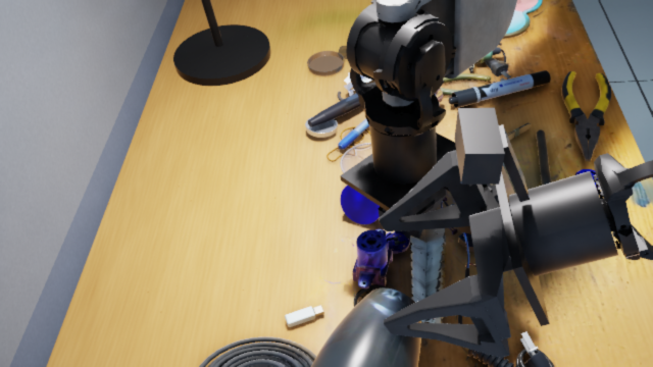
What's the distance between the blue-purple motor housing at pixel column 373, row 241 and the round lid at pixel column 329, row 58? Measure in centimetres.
The distance of the blue-purple motor housing at pixel column 373, row 241 from the round lid at pixel column 329, row 58 is about 37.3 cm.

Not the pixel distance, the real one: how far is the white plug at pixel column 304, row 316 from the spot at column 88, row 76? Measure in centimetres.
Taking depth into account, the white plug at pixel column 304, row 316 and the spot at column 88, row 76 are 39.0 cm apart.

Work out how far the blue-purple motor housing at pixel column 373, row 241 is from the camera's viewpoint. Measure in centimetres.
The estimated depth of the blue-purple motor housing at pixel column 373, row 241 from the camera is 65.7 cm.

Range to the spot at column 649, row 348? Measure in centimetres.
The spot at column 649, row 348 appears at a camera distance of 58.1 cm.

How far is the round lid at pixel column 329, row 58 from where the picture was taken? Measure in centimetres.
The round lid at pixel column 329, row 58 appears at a camera distance of 94.6 cm.

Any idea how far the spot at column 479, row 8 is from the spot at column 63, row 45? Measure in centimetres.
From the spot at column 479, row 8 to the spot at column 63, row 45 it is 44.7 cm.

